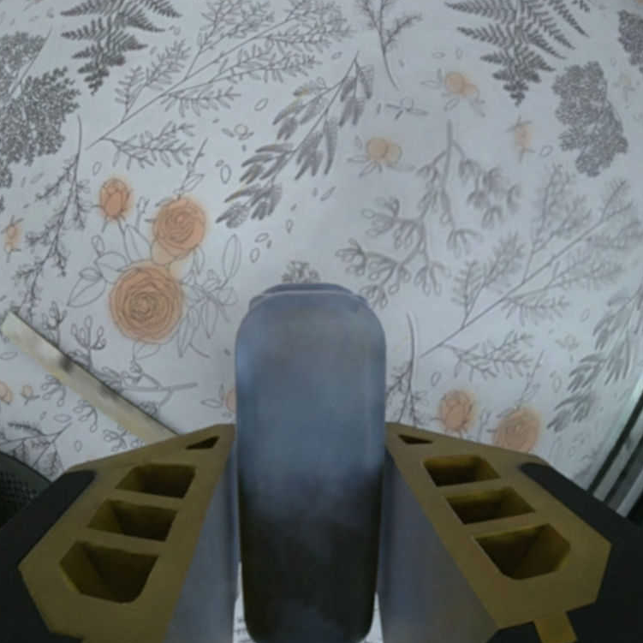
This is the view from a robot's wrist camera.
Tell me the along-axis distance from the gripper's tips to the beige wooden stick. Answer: 10.4 cm
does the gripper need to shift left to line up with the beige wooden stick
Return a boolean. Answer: true
